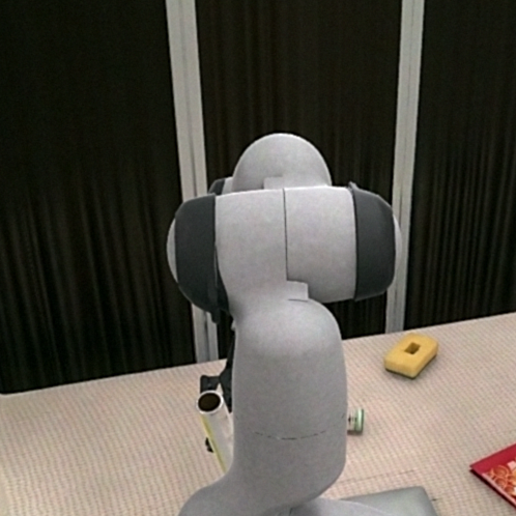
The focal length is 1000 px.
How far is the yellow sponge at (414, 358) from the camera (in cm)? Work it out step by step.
True span ≈ 7.4 cm
Endpoints: (397, 343), (424, 367)
Span in the image = √((424 - 397)² + (367 - 343)²) = 36 px
Distance from the camera = focal length · true span / span in the image = 1000 · 7.4 / 36 = 205.6 cm
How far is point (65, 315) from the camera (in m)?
2.131
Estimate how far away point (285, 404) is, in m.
0.888
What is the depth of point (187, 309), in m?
2.193
